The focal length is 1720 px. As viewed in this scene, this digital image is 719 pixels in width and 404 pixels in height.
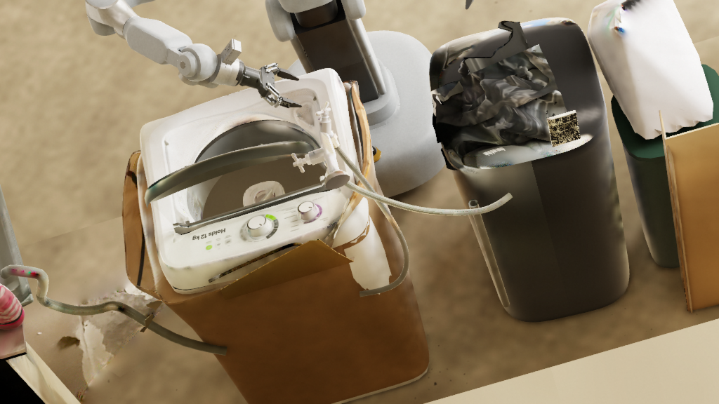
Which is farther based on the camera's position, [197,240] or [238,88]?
[238,88]

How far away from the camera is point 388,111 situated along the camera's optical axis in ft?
18.014

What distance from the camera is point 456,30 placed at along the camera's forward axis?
5.964 m

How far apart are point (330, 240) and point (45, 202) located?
70.12 inches

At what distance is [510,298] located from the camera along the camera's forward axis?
5.218 metres

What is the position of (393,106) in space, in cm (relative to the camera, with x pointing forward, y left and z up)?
(550.5, -10.9, 30.6)

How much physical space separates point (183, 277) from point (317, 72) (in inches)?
29.14

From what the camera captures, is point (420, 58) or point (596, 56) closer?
point (596, 56)

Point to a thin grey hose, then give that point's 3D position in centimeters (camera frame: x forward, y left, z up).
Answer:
(401, 241), at (461.2, -11.4, -10.6)

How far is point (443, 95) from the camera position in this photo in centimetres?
463.8

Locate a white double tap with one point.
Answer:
(328,143)

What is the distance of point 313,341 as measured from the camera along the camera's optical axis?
4.959 m

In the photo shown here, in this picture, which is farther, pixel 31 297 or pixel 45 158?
pixel 45 158

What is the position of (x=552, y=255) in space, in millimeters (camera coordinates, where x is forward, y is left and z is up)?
(4969, -558, -155)

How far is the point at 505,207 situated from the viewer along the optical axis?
470.6 centimetres

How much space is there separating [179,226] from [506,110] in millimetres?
927

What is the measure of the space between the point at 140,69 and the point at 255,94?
54.98 inches

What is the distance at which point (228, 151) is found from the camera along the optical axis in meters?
4.968

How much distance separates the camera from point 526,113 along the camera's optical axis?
452.9cm
